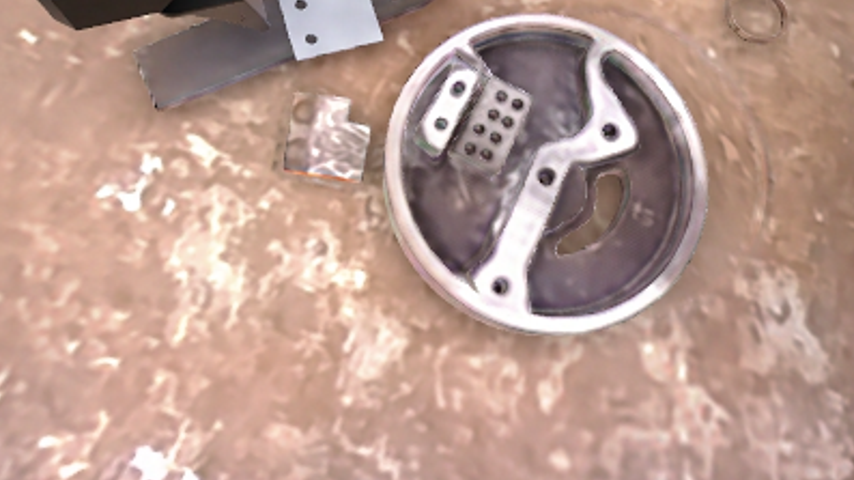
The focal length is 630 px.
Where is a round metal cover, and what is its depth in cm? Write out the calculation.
Location: (480, 128)
Edge pixels: (382, 174), (707, 174)
Size in pixels = 707 - 382 = 325 px
Actual size: about 14.9 cm
Depth = focal length * actual size / size in pixels = 630 * 14.9 / 325 = 28.9 cm
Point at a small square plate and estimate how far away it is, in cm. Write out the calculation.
Location: (330, 5)
Edge pixels: (286, 27), (372, 7)
Size in pixels = sqrt((372 - 286)^2 + (27 - 7)^2) = 88 px
Actual size: about 4.2 cm
Depth = focal length * actual size / size in pixels = 630 * 4.2 / 88 = 30.1 cm
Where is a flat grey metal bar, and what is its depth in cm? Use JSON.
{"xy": [211, 44], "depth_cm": 29.3}
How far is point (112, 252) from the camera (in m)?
0.265
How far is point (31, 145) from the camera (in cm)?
27.3
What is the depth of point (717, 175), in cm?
31.7
